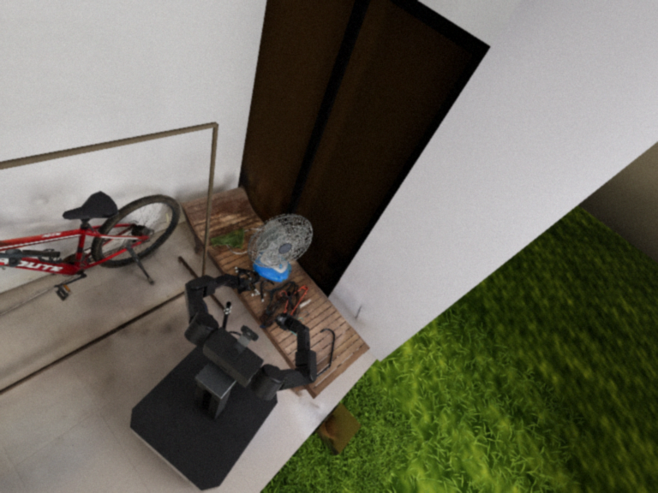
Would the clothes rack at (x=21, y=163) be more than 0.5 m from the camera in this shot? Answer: Yep.
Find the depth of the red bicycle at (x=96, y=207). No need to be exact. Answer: 1.7 m.
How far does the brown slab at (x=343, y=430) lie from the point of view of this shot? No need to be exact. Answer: 2.2 m.
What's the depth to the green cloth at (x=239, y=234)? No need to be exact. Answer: 2.5 m.
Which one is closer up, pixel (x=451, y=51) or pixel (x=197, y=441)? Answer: Pixel (x=451, y=51).
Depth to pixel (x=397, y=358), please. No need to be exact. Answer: 2.8 m.
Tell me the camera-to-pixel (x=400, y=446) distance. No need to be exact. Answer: 2.4 m.
